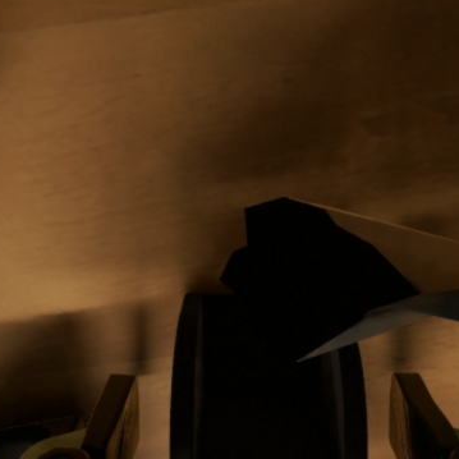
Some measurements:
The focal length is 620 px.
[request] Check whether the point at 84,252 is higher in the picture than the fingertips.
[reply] yes
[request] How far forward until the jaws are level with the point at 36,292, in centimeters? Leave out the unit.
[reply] 0.7
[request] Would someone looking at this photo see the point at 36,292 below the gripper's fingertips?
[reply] no
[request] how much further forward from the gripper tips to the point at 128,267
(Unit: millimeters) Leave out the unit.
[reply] 7
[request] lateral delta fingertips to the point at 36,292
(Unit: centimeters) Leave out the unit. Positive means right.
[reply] -6.5
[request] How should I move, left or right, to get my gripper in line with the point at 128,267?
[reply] left
